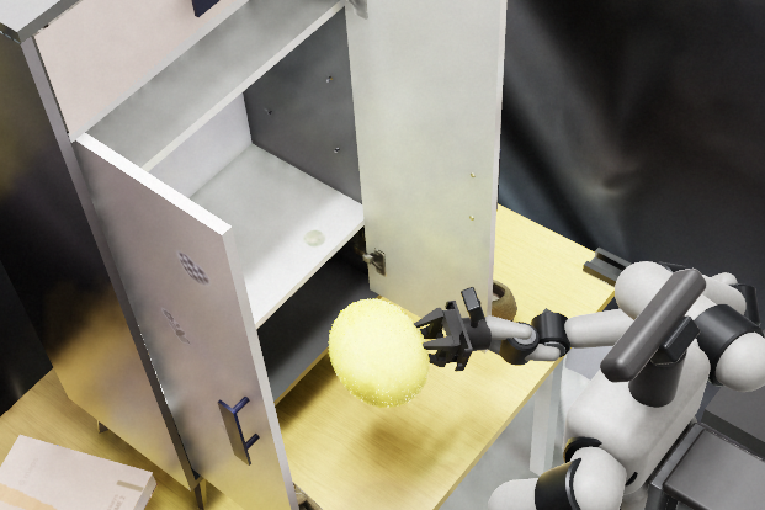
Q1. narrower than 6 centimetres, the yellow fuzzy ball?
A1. Nope

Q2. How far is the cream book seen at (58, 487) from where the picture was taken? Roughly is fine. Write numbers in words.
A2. Two hundred four centimetres

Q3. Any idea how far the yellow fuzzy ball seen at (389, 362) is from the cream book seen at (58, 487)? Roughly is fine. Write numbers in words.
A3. Sixty-four centimetres

